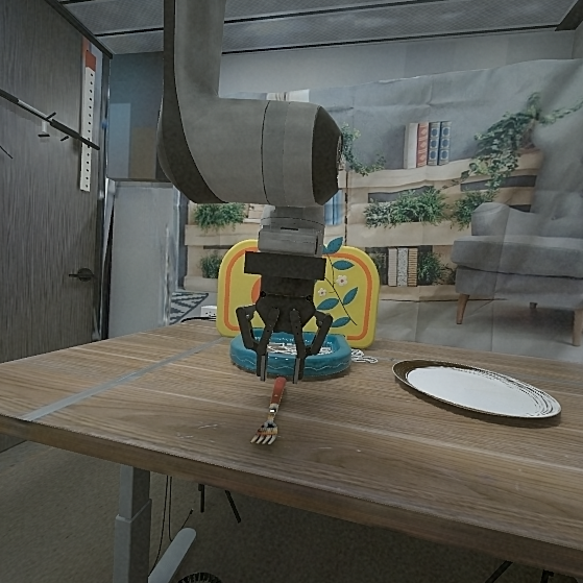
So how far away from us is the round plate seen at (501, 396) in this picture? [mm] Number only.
469
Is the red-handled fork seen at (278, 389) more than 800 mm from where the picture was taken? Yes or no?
No
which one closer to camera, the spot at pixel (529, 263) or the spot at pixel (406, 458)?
spot at pixel (406, 458)
